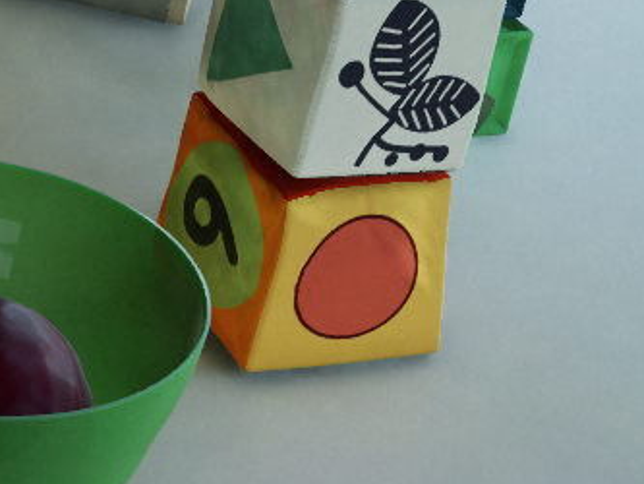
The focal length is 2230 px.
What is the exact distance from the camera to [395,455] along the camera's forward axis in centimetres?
81.1

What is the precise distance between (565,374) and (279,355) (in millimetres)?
125

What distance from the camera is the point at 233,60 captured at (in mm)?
808

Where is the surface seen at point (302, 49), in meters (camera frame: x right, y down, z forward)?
(-0.007, -0.067, 0.774)

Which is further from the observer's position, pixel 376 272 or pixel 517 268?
pixel 517 268

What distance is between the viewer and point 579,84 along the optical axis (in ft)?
3.744

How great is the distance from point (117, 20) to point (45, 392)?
445mm

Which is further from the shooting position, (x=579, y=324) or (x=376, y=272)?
(x=579, y=324)

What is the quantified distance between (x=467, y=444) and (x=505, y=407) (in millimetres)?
34

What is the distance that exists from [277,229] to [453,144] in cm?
7.4

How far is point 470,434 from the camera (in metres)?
0.834

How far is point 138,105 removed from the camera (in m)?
1.015

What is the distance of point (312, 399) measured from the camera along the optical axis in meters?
0.832

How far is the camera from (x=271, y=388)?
83.3cm

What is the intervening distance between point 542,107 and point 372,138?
32.4cm

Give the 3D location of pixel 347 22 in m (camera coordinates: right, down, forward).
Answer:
(0.009, -0.075, 0.760)

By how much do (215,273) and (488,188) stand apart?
216mm

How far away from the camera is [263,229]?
0.810 metres

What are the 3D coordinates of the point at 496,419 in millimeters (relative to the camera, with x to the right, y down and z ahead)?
(66, 67, 847)

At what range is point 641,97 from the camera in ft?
3.749
